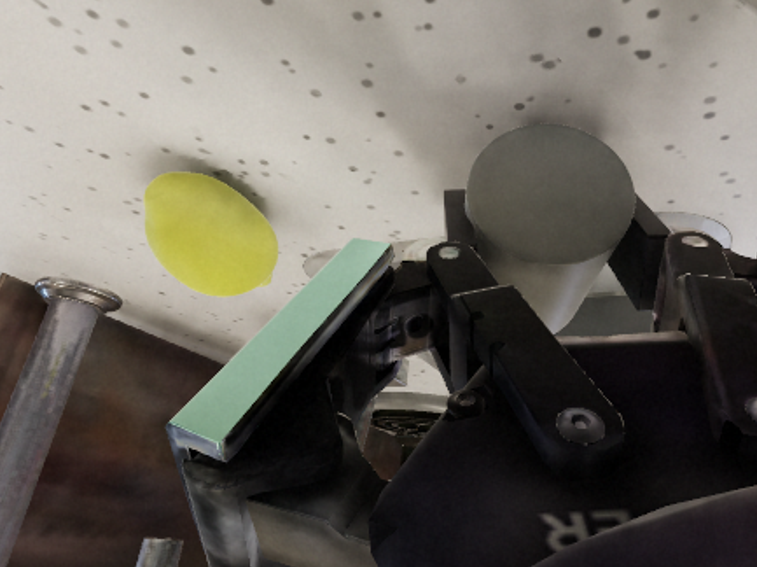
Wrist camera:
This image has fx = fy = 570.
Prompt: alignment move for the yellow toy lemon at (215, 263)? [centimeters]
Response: left: 10.5 / down: 2.7

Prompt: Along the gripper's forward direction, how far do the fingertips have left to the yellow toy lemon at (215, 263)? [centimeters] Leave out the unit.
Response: 1.7

